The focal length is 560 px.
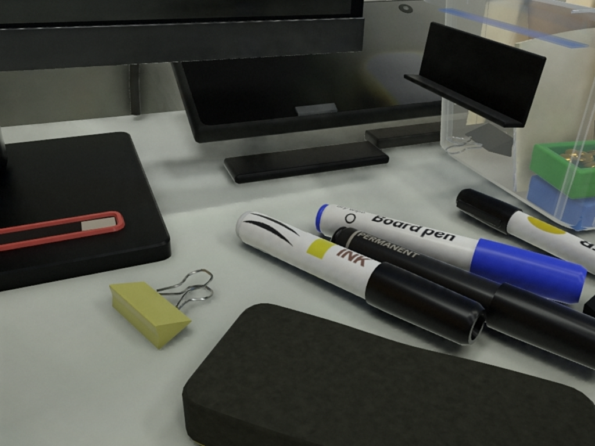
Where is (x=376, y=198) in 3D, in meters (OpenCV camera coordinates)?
(0.050, -0.015, 0.355)

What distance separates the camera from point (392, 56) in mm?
445

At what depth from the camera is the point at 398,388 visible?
189 mm

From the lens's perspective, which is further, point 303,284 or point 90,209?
point 90,209

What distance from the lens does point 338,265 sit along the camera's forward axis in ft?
0.846

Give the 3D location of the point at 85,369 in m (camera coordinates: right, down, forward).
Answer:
(-0.083, 0.058, 0.221)

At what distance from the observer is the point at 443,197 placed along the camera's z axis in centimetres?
35.8

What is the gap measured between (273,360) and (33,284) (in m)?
0.137

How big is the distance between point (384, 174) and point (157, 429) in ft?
0.800

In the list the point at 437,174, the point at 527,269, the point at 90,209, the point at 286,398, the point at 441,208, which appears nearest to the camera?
the point at 286,398

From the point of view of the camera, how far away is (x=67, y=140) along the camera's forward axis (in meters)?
0.402

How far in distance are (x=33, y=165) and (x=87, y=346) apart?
17.9 cm

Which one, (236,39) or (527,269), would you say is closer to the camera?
(527,269)

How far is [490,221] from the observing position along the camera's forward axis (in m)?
0.316

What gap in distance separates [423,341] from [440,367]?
0.135 feet

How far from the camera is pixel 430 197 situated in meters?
0.359

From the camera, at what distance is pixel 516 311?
0.751ft
